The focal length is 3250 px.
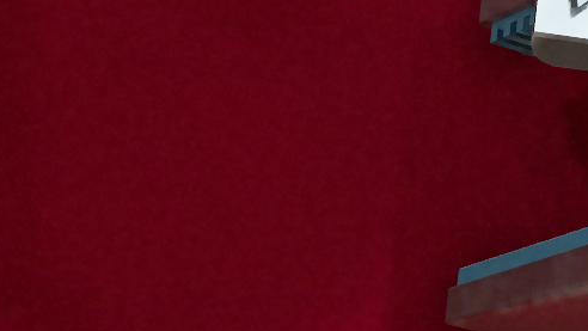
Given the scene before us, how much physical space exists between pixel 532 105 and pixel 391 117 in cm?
2.4

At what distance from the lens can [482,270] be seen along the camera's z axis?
0.510 m

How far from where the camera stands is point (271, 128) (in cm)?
54.3

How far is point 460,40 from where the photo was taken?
54.5cm

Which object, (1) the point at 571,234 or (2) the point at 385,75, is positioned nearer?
(1) the point at 571,234

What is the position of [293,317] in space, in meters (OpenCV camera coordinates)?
(0.000, 0.025, 0.533)

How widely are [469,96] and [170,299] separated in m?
0.060

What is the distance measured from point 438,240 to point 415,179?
0.011 meters

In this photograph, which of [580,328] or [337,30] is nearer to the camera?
[580,328]

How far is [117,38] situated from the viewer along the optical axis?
550mm

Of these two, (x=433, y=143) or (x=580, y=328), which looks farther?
(x=433, y=143)

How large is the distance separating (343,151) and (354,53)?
17 mm

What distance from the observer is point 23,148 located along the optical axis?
545 mm

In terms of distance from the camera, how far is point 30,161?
1.786 ft

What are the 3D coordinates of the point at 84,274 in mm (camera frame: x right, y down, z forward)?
(-35, 18, 538)

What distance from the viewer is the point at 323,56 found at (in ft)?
1.790

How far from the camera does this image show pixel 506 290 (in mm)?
500

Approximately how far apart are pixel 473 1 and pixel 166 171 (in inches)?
2.32

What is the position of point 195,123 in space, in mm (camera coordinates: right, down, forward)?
(-16, -7, 544)

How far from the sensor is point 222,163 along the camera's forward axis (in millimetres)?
542
